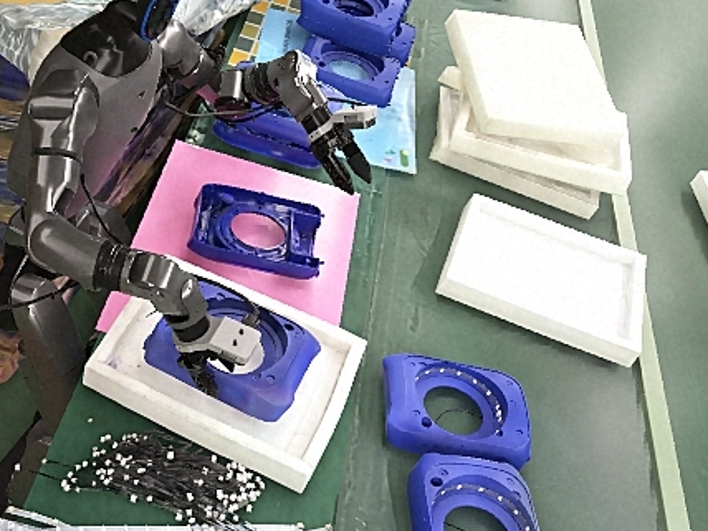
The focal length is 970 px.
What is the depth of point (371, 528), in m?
1.331
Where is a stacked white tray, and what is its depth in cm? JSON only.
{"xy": [500, 66], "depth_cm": 198.0}
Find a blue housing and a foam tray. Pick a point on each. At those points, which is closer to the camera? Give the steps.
Blue housing: at (260, 391), depth ≈ 134.3 cm
Foam tray: at (515, 253), depth ≈ 181.1 cm
Comparison: 134.3 < 181.1
Answer: blue housing
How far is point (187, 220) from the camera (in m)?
1.701
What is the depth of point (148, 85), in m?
1.420
